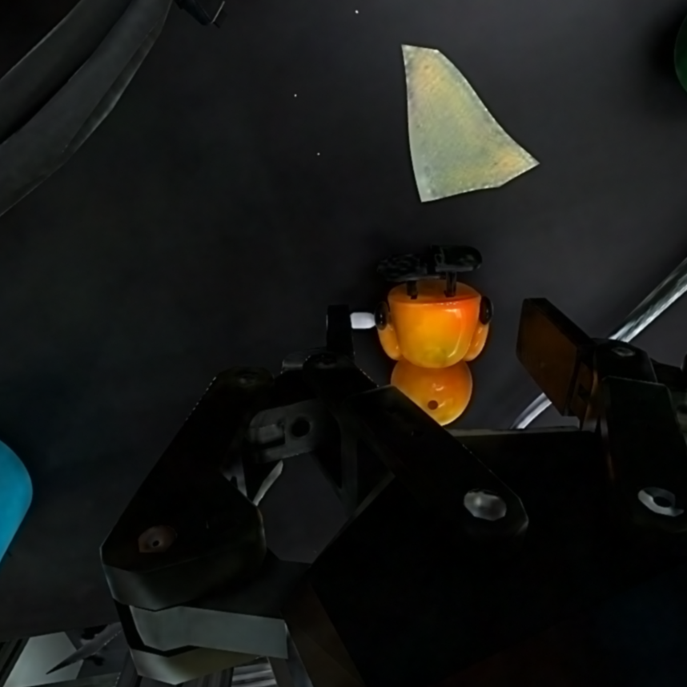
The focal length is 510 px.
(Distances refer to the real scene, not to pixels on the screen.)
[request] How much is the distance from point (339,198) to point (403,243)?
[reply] 2.7 cm
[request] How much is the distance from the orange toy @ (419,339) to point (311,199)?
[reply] 6.0 cm
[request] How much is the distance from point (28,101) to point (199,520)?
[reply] 6.1 cm
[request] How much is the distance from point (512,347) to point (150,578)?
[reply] 16.3 cm
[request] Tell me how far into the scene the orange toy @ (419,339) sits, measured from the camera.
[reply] 17.2 cm
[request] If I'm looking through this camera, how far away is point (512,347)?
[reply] 20.2 cm
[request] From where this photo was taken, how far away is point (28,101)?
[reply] 5.8 cm
